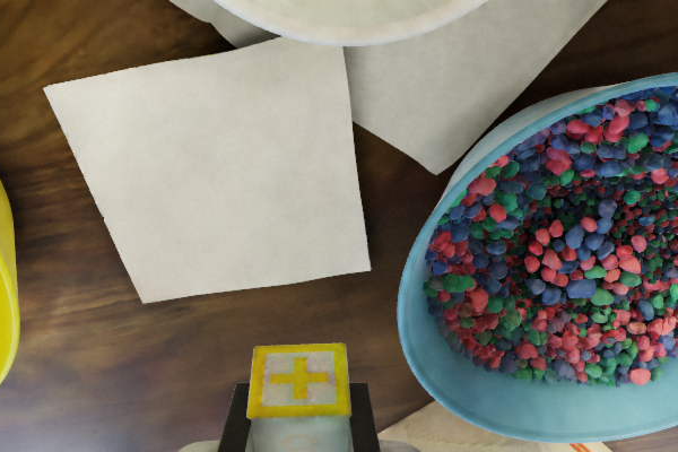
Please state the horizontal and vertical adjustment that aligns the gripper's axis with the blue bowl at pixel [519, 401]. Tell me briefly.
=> Go 3.9in right and 1.9in down.
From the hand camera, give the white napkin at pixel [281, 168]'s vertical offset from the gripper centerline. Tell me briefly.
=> Moving 2.4in up aligns it.
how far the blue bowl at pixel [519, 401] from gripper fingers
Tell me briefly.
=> I'd put it at 5.3in.
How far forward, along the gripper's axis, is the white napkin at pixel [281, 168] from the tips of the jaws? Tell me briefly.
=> About 3.6in, forward only.
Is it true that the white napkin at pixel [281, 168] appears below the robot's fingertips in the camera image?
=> No.
